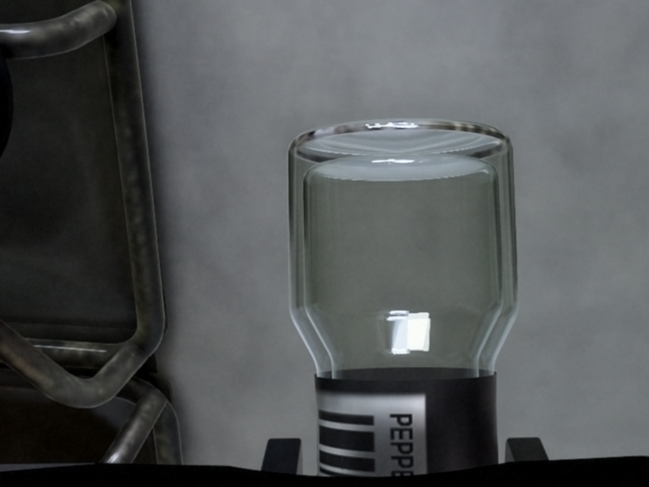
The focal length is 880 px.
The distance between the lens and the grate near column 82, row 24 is 20.4 centimeters.
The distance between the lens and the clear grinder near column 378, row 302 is 15.7 centimeters.
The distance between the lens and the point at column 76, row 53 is 24.5 centimeters.
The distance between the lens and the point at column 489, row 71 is 21.9 centimeters.
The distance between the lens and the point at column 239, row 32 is 22.5 centimeters.
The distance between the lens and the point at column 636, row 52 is 21.2 centimeters.
